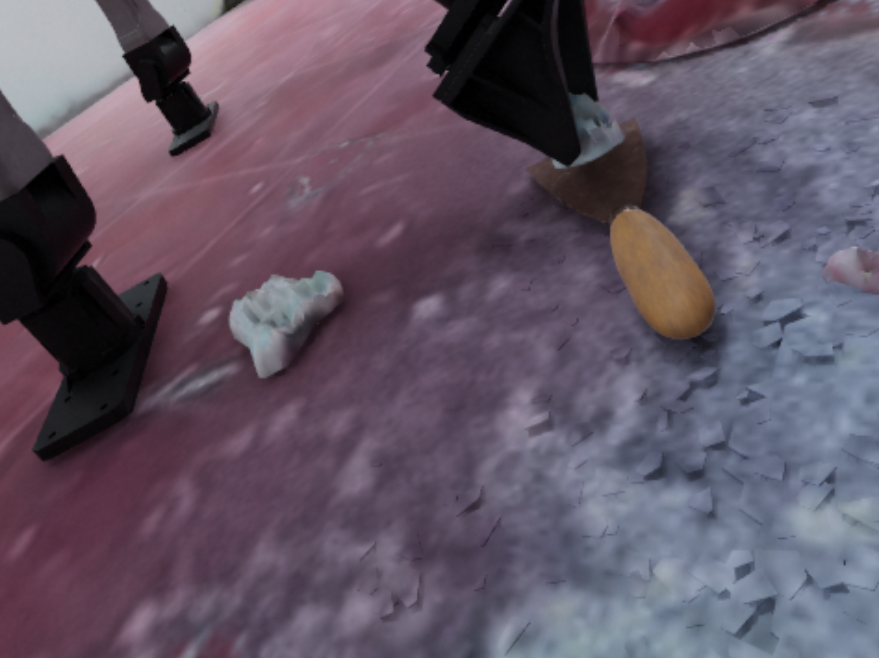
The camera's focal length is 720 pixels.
Grasp planning: width of the white irregular chunk at (299,306)? Answer in inches. Just the number. Answer: 2.8
At what distance from the camera does the brown metal scraper at (603,184) appear? Answer in inches. Just the number. Answer: 15.8
